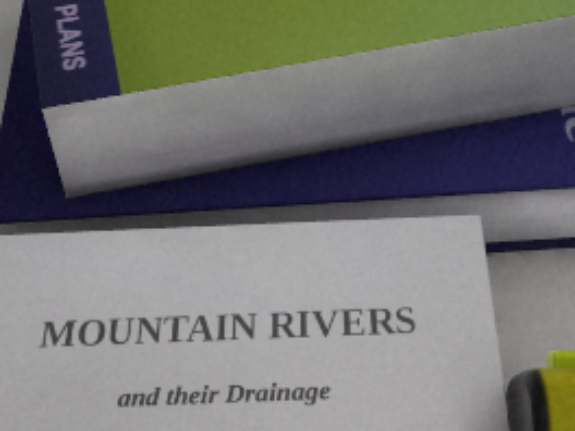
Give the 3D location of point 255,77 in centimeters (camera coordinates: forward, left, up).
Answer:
(41.6, 1.1, 4.7)

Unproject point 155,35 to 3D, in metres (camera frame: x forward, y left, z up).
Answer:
(0.429, 0.047, 0.063)

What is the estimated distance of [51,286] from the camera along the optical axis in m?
0.405

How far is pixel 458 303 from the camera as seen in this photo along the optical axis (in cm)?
39.0

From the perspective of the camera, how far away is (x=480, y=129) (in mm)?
451

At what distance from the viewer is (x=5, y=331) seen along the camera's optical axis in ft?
1.288

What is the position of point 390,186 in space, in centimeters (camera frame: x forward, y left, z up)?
(43.4, -3.7, 1.0)

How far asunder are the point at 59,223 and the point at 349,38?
0.407ft

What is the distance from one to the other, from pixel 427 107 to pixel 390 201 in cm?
3.7

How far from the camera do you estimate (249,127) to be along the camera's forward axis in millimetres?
432

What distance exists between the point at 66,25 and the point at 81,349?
122 millimetres

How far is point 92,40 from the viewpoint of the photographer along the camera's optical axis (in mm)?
429

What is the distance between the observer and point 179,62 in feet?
1.374

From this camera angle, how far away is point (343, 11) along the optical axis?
1.418 feet

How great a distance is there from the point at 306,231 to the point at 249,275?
2.7 centimetres

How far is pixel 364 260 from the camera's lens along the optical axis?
40.5 centimetres
